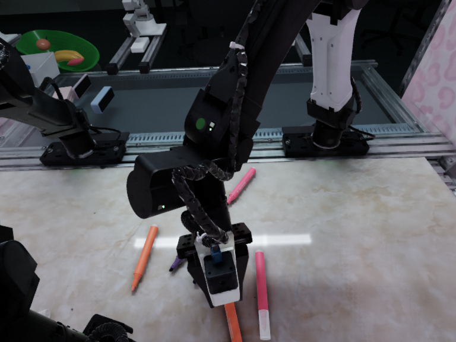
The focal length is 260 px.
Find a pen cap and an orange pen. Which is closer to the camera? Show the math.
Pen cap: pixel (264, 322), depth ≈ 37.4 cm
Orange pen: pixel (152, 233), depth ≈ 48.4 cm
Compare the depths: 37.4 < 48.4
Answer: pen cap
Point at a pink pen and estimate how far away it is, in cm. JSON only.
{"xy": [249, 173], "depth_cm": 57.9}
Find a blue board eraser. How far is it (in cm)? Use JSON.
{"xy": [102, 101], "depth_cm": 78.9}
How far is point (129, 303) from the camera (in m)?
0.414
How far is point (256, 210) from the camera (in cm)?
52.9
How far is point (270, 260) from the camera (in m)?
0.453
